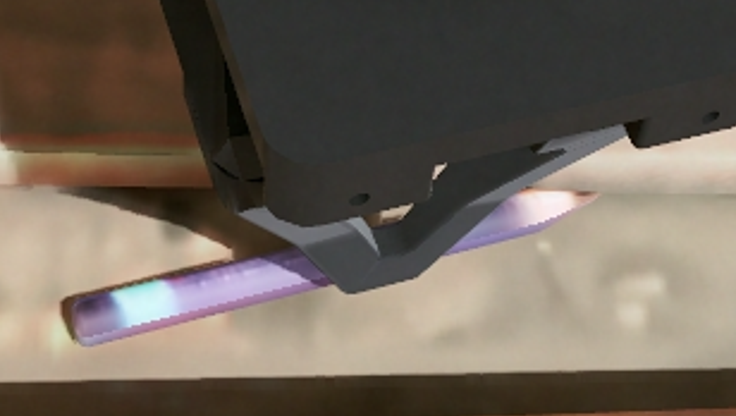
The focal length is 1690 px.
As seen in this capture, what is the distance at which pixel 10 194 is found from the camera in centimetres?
31.4

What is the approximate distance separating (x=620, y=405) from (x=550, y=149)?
3.07 inches

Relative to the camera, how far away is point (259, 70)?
0.627 feet

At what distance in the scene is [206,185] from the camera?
317 mm

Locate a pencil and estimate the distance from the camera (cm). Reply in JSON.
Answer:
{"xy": [259, 285], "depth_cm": 29.9}

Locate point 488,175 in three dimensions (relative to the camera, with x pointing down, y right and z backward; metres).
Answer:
(-0.005, 0.019, -0.260)

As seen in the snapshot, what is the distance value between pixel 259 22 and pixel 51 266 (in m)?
0.124

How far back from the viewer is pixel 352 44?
0.637 ft

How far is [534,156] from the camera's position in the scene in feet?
0.820

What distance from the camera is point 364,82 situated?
191 mm

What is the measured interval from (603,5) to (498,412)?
11.4 centimetres

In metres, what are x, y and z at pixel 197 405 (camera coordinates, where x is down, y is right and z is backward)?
(0.033, -0.029, -0.294)

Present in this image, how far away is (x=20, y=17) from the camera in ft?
1.060

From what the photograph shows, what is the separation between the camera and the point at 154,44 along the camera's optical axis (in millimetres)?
322
